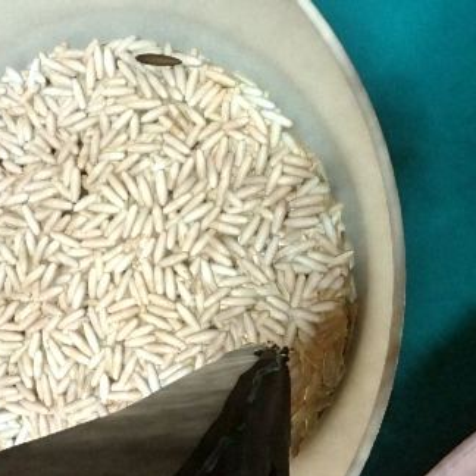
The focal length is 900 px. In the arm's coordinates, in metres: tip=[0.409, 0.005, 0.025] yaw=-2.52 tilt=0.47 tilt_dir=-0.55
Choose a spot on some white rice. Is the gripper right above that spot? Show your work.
White rice: pixel (6, 182)
Where the gripper would land: (451, 346)
Error right in the image ≈ -0.082 m
Error up in the image ≈ 0.030 m
Image right, in the arm's axes = (cos(yaw), sin(yaw)) = (cos(-2.52), sin(-2.52)) = (-0.813, -0.582)
Image up, in the arm's axes = (-sin(yaw), cos(yaw)) = (0.582, -0.813)
Move = error right × image right + error up × image up = -0.082 × (-0.813, -0.582) + 0.030 × (0.582, -0.813) = (0.084, 0.023) m
Target = tip + move = (0.409, 0.005) + (0.084, 0.023) = (0.493, 0.028) m
Length of the move = √(0.084² + 0.023²) = 0.087 m
Lined up (within 0.02 m)? 0.087 ≥ 0.02, so no
